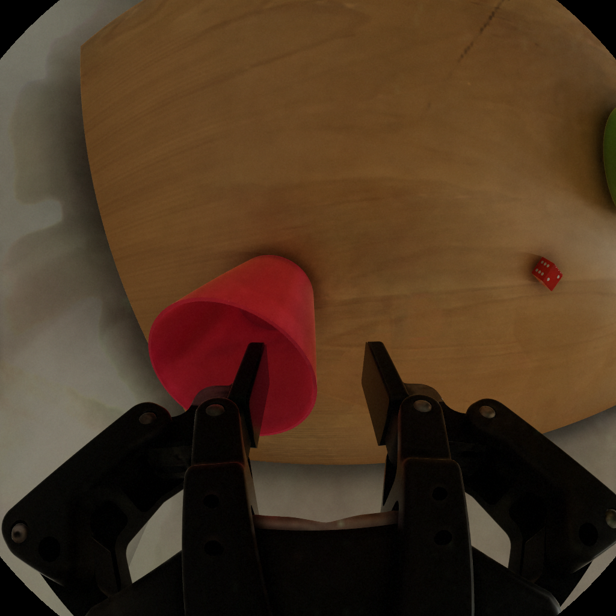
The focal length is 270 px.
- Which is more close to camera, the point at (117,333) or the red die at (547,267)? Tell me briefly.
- The red die at (547,267) is closer.
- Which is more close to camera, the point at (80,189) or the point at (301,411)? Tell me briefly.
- The point at (301,411) is closer.
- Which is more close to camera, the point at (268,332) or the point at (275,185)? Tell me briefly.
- The point at (275,185) is closer.
